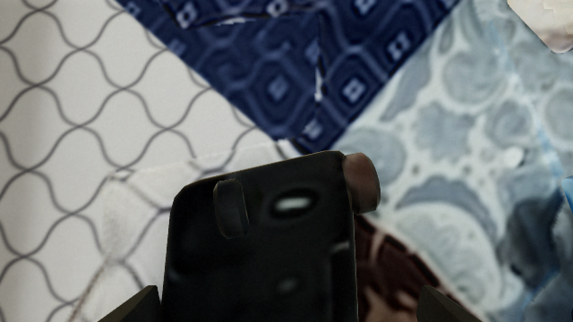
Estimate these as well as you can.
**How far back from the lens is the spot at pixel (x=171, y=313)?**
4.6 inches

**Need depth of the spot at pixel (x=440, y=319) from the camera.**
4.1 inches

**what depth is the spot at pixel (x=214, y=268) at**
4.7 inches

**Are the camera and the spot at pixel (x=326, y=254) less than 3.2 inches apart? True or false?**
false

**what is distance of the spot at pixel (x=209, y=254) to the camera**
4.7 inches

**Report the depth value at the spot at pixel (x=215, y=309).**
4.6 inches

**Camera-to-spot at pixel (x=317, y=186) range?**
4.8 inches

